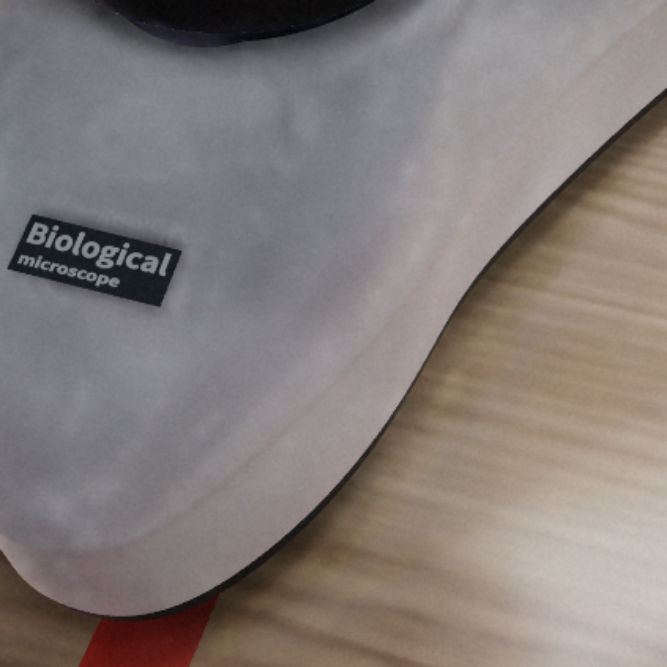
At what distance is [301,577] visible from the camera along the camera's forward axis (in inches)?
6.83

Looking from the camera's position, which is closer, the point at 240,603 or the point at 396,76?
the point at 396,76

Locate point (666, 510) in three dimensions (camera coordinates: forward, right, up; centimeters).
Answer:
(17.3, 6.1, -3.3)

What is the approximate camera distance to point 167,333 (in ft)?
0.461

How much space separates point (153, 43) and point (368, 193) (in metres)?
0.041

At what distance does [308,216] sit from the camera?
13.9cm

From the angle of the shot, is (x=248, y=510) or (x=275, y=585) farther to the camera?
(x=275, y=585)

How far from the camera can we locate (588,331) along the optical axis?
0.197 m

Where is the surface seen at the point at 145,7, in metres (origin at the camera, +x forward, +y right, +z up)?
(0.140, -0.027, 0.047)

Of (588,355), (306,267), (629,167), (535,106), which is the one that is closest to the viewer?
(306,267)

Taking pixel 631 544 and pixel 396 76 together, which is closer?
pixel 396 76

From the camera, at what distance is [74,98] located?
15.1cm

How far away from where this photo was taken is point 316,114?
0.460 ft

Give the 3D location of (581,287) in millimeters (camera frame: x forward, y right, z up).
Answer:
(203, 53, 10)

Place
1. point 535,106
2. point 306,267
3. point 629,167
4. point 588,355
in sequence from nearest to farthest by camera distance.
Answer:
point 306,267, point 535,106, point 588,355, point 629,167

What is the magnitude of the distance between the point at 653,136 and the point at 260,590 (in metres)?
0.140

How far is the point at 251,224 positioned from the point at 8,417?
0.147 feet

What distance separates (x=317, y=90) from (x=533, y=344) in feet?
0.263

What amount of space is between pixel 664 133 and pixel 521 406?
0.085m

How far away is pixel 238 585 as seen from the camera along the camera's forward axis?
0.174 metres

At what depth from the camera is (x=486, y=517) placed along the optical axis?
0.578 ft

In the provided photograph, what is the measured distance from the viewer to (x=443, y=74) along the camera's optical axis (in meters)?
0.146

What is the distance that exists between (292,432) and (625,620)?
0.224 feet
